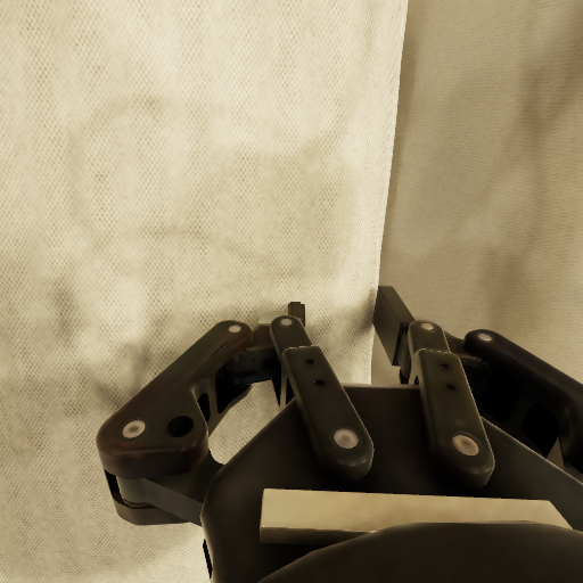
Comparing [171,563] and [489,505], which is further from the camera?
[171,563]

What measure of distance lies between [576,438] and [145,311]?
135 millimetres

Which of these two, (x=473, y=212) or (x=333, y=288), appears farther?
(x=473, y=212)

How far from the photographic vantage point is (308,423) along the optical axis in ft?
0.253

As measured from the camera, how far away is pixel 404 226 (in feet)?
1.444

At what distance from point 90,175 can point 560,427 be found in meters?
0.166

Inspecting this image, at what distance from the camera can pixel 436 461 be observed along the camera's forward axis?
0.071 metres

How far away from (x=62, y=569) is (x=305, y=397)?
174 millimetres

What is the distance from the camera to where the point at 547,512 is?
0.200 ft

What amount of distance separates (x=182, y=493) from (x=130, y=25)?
0.140 meters

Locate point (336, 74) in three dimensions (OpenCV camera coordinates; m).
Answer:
(0.016, -0.079, 0.122)

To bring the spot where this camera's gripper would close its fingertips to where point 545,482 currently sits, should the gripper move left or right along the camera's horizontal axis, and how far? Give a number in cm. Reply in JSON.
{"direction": "right", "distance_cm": 3.0}

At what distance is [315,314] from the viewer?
14.5 centimetres

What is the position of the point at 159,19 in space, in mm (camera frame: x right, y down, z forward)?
(-44, -90, 110)

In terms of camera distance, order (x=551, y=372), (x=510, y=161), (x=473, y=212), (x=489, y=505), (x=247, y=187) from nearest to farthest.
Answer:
(x=489, y=505) → (x=551, y=372) → (x=247, y=187) → (x=510, y=161) → (x=473, y=212)

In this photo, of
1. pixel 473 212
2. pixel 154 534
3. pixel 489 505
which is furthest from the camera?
pixel 473 212

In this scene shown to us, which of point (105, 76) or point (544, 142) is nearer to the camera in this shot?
point (105, 76)

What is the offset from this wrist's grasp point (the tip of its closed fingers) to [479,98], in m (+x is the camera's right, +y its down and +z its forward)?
(0.171, -0.204, 0.174)

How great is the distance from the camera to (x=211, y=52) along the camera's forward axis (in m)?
0.113

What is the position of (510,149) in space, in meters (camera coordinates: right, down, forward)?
(0.212, -0.137, 0.323)

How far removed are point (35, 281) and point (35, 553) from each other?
0.133 meters

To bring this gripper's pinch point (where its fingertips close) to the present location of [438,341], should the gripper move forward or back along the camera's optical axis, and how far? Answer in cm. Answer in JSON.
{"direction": "back", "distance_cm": 5.6}

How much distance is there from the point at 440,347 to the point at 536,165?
294mm

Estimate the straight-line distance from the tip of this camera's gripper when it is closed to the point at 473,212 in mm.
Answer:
271

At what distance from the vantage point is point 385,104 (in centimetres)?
14.0

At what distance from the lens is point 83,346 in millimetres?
126

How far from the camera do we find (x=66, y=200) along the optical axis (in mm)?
119
